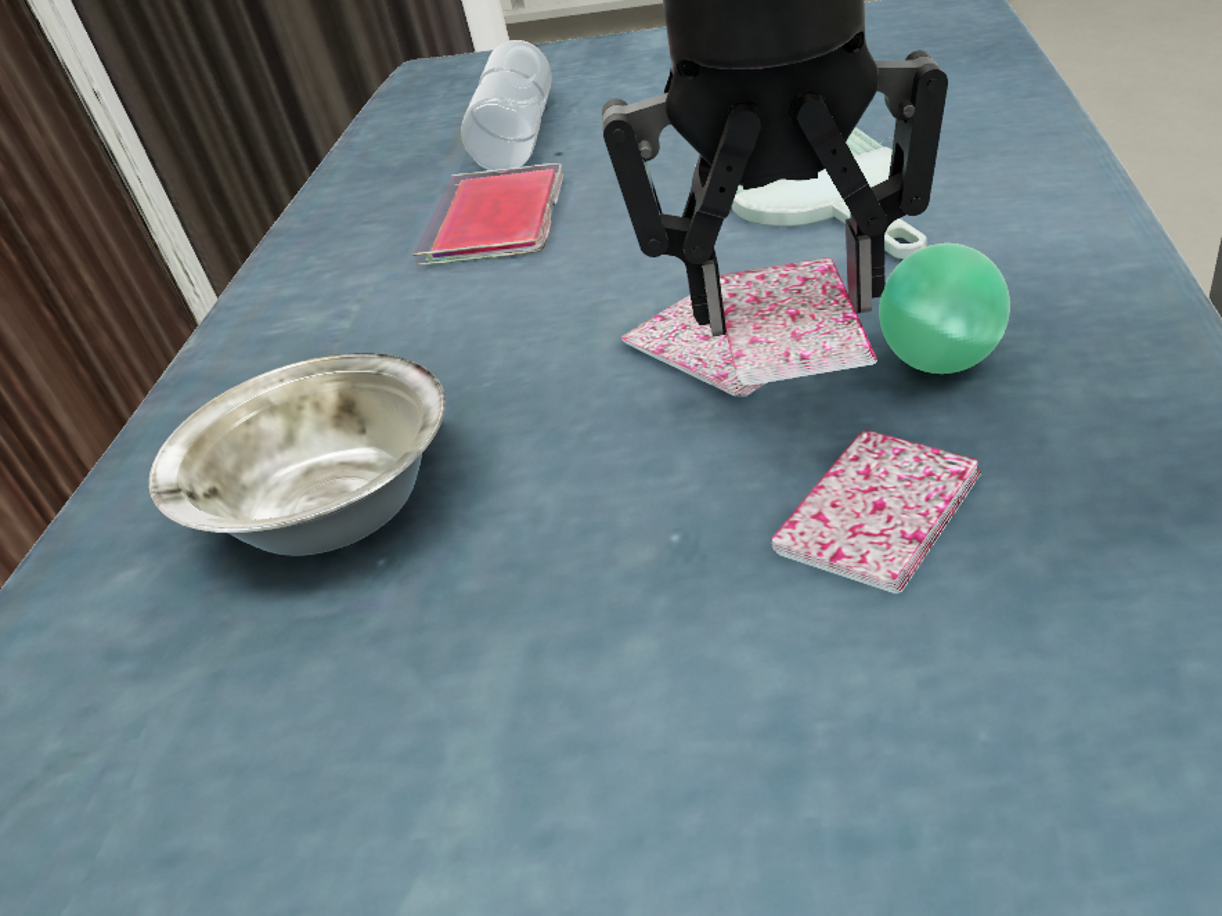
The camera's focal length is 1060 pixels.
Planning a pinch grasp on the green ball at (925, 321): how wide is it, in m? No need to be exact. -> Maybe 0.06m.
Determine the physical width of the bowl at (224, 465). Give it in m. No need to be exact. -> The bowl at (224, 465): about 0.13m.
Which of these is closer to the viewer: the red flat box at (507, 223) or the green ball at (925, 321)? -> Should be the green ball.
